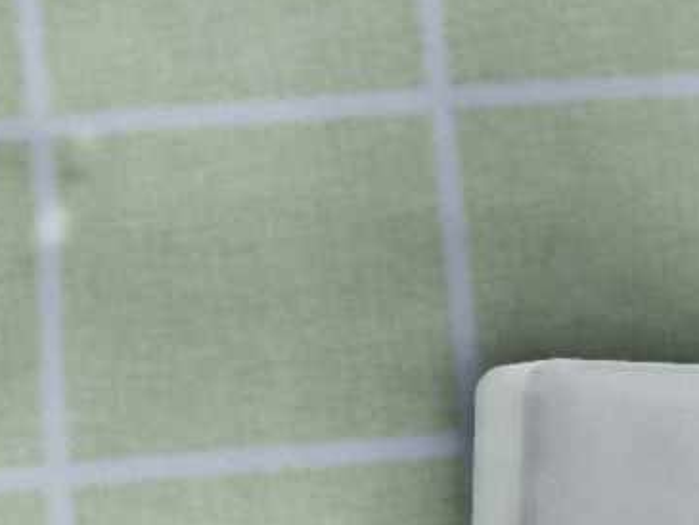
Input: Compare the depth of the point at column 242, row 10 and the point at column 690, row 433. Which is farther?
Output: the point at column 242, row 10
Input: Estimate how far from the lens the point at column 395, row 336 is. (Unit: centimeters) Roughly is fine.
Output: about 15 centimeters
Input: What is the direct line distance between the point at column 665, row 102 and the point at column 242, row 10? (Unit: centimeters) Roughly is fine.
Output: about 5 centimeters
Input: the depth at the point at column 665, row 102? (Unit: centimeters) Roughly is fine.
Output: about 16 centimeters
